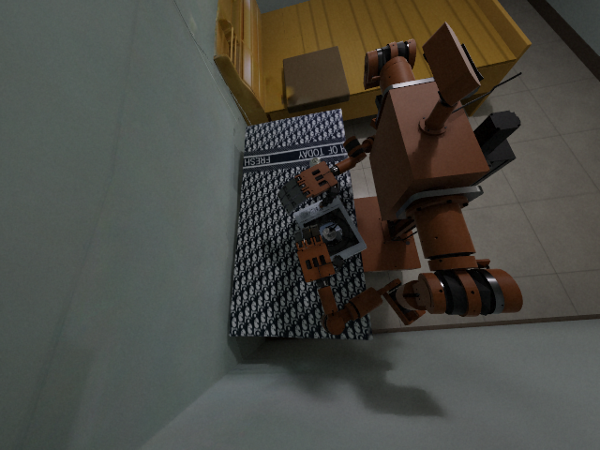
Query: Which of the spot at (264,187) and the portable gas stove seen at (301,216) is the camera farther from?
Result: The spot at (264,187) is more distant.
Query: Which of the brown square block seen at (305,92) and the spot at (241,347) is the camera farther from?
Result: The brown square block seen at (305,92) is more distant.
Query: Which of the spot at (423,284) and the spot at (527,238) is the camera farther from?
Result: The spot at (527,238) is more distant.
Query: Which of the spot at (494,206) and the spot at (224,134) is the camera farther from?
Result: The spot at (494,206) is more distant.
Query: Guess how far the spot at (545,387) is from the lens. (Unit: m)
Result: 0.59 m or so.
